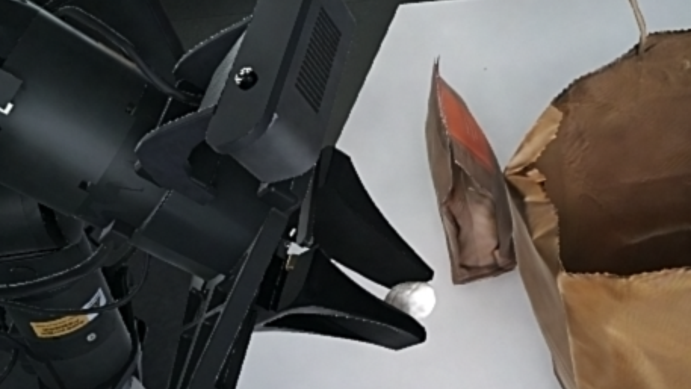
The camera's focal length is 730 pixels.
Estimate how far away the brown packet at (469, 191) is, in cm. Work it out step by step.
Actual size ≈ 17.7 cm
Opposite edges: (449, 86), (487, 278)
Size in pixels = √((487 - 449)² + (278 - 86)²) = 196 px
Distance from the camera = focal length × actual size / size in pixels = 730 × 17.7 / 196 = 65.9 cm
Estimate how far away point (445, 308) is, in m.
0.663
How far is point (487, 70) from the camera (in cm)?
89.9
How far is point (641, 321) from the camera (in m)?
0.350
